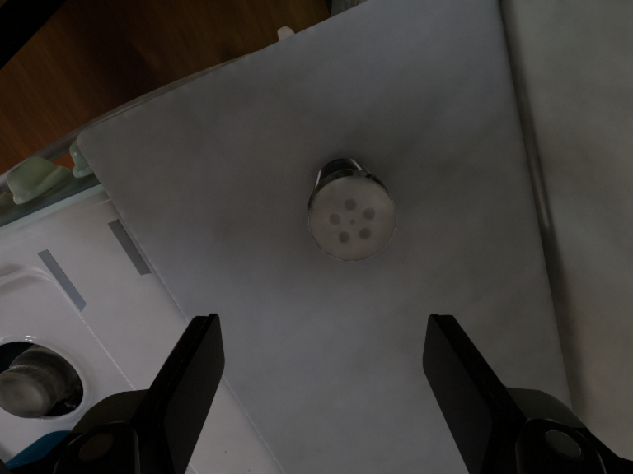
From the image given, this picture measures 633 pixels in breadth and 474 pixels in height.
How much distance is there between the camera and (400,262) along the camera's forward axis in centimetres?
24.0

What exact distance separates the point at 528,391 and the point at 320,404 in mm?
256

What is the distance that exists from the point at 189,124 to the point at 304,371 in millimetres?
223

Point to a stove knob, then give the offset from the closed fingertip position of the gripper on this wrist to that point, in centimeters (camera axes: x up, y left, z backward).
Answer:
(27, 186), offset (7.6, 26.0, -17.0)

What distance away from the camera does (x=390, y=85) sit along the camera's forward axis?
199 mm

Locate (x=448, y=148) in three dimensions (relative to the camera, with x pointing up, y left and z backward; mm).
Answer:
(61, -91, -211)

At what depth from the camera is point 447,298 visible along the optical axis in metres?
0.249

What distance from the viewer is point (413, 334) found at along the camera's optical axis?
26.1 centimetres

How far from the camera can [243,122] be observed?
0.208 meters

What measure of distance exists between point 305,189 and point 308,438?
248mm

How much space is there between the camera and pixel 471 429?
0.228 feet

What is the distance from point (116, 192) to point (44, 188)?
11.4 centimetres

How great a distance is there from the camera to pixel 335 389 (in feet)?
0.929

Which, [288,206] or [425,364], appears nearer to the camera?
[425,364]

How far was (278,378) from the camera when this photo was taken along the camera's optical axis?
0.920 feet

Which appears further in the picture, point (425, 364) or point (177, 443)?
point (425, 364)

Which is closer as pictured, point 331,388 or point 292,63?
point 292,63

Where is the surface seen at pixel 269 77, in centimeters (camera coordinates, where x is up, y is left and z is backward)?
(10.3, 3.0, -19.9)
